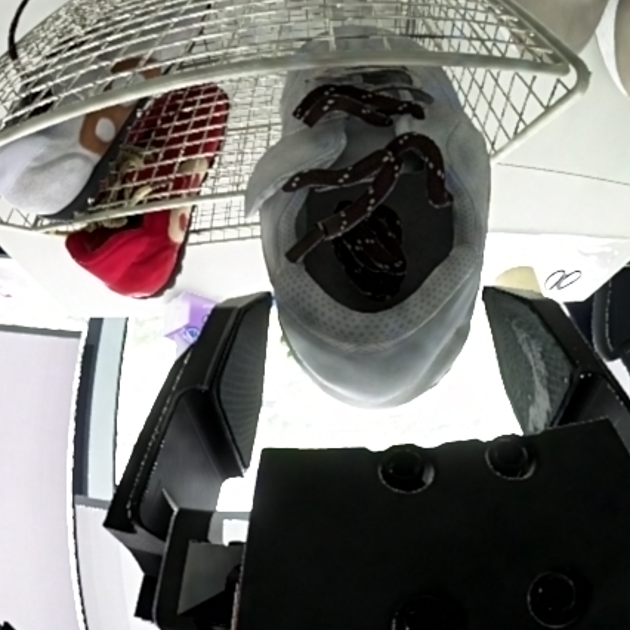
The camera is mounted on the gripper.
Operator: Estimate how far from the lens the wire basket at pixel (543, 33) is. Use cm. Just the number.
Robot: 7.6
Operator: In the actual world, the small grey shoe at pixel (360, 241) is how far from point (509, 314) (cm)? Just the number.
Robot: 4.3
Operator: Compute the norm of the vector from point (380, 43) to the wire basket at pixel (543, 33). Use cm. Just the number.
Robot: 6.6
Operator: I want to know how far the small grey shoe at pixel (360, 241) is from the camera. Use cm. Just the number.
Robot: 9.6
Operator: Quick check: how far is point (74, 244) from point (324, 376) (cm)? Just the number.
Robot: 17.7
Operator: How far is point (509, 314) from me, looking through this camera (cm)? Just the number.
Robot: 8.6
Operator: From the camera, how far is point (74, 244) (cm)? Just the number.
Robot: 17.9
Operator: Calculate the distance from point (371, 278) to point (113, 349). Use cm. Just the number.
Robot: 123.5
